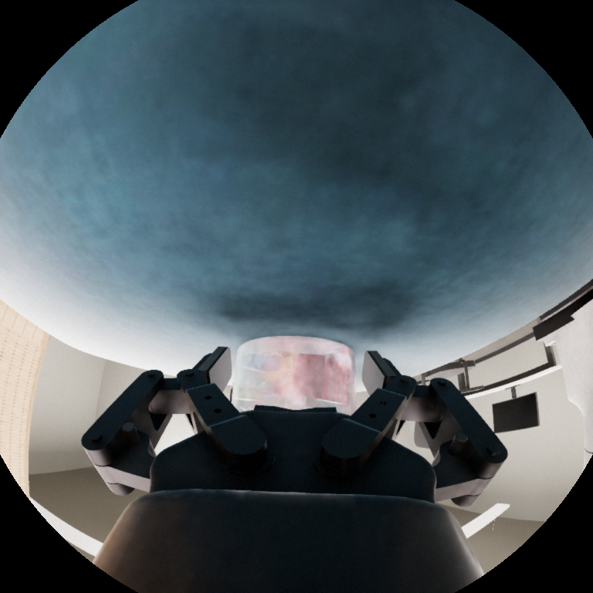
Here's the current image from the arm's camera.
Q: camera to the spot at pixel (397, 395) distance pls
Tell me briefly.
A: Around 7.5 cm.
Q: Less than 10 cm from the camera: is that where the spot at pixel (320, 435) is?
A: yes
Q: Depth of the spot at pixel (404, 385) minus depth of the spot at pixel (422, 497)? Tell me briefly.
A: Just about 5.5 cm.
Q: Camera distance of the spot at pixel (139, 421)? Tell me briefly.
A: About 6.4 cm from the camera.
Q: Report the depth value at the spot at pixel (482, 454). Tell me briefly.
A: Roughly 4.2 cm from the viewpoint.
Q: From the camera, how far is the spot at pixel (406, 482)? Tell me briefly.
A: Estimated at 4.1 cm.
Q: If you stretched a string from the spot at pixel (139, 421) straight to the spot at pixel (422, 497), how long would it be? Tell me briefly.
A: About 9.5 cm, straight-line.
